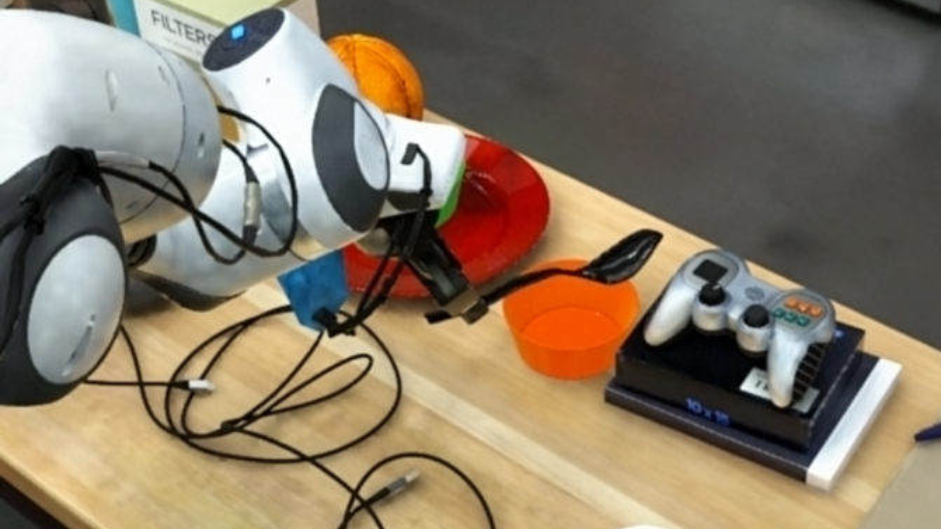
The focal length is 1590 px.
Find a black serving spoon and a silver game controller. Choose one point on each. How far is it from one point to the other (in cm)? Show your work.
Black serving spoon: at (631, 250), depth ≈ 138.2 cm
Silver game controller: at (760, 324), depth ≈ 126.4 cm
Offset in the image plane ≈ 11.2 cm
Depth offset = 138.2 - 126.4 = 11.8 cm
Straight-line distance = √(offset in the image plane² + depth offset²) = √(11.2² + 11.8²) = 16.3 cm
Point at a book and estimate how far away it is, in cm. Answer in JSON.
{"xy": [822, 477], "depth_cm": 126.8}
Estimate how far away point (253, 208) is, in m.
0.979
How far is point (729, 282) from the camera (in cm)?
131.0
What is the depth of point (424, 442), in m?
1.335
